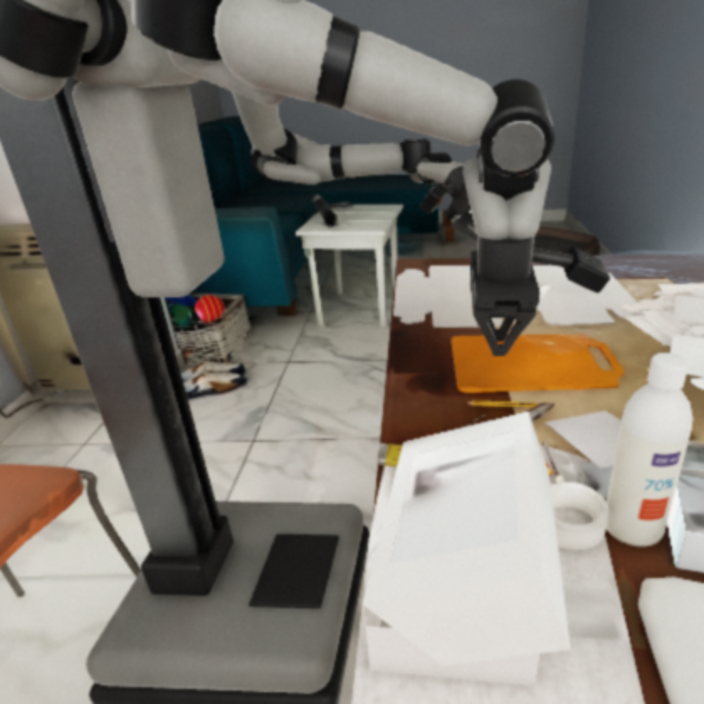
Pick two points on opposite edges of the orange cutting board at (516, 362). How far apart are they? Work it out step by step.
Physical size ≈ 24.0 cm
Endpoints: (453, 364), (618, 360)
Apparent size = sqrt((618 - 453)^2 + (364 - 360)^2) = 165 px
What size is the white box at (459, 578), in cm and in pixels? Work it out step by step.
Physical size ≈ 19.7 cm
Endpoints: (442, 431), (472, 680)
Apparent size = sqrt((472 - 442)^2 + (680 - 431)^2) = 251 px
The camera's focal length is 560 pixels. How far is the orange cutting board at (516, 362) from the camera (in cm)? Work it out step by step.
Depth = focal length * physical size / apparent size = 560 * 24.0 / 165 = 81.5 cm
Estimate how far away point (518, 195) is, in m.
0.547
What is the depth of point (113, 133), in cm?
71.2
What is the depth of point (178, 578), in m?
1.133
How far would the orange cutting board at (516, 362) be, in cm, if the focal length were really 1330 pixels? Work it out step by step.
Depth = focal length * physical size / apparent size = 1330 * 24.0 / 165 = 193.5 cm
